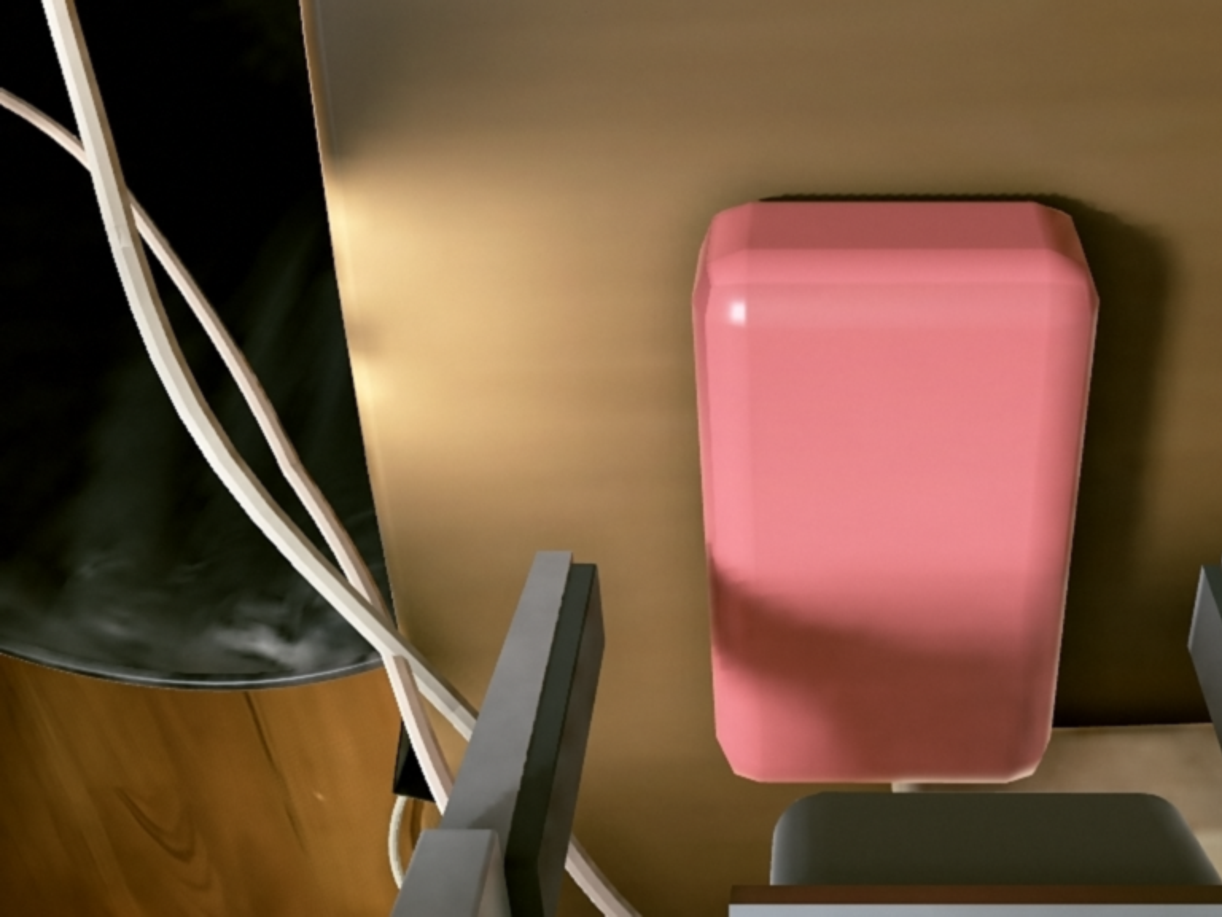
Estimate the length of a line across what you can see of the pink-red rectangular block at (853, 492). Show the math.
True span ≈ 4.3 cm
Endpoints: (703, 492), (1077, 492)
Span in pixels = 1077 − 703 = 374 px
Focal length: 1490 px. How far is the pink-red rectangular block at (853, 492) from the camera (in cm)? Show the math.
Distance from the camera = focal length × true span ÷ span in pixels = 1490 × 4.3 ÷ 374 = 17.1 cm
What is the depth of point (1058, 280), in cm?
15.8
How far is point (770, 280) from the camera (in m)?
0.158
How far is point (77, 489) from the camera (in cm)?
48.4
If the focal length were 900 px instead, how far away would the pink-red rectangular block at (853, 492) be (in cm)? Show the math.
Distance from the camera = focal length × true span ÷ span in pixels = 900 × 4.3 ÷ 374 = 10.3 cm
